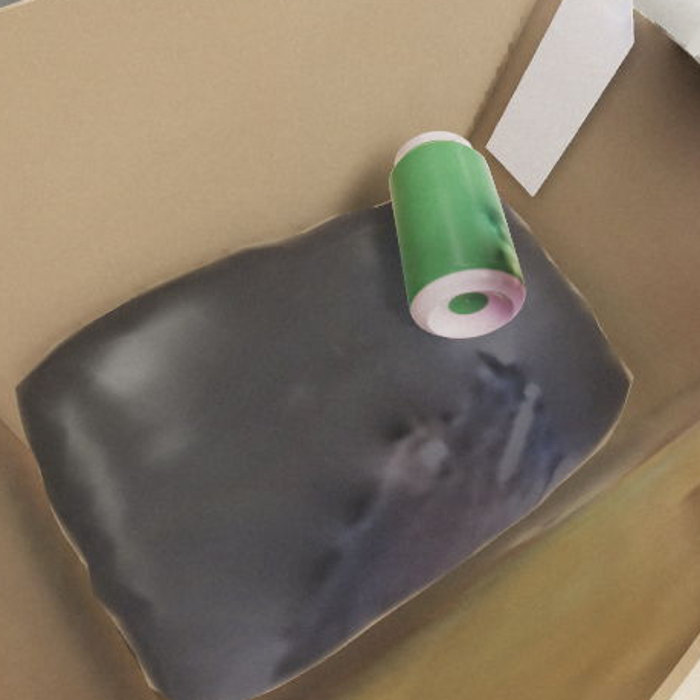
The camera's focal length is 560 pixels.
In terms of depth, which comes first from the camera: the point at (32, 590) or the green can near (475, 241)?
the point at (32, 590)
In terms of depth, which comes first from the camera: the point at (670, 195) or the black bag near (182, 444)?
the black bag near (182, 444)
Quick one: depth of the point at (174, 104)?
I'd estimate 0.237 m.
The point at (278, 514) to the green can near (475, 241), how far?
Roughly 0.169 m in a straight line.
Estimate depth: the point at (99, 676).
Its depth is about 0.242 m.
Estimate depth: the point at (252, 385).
About 0.285 m from the camera.
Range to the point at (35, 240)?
It's roughly 0.247 m from the lens.
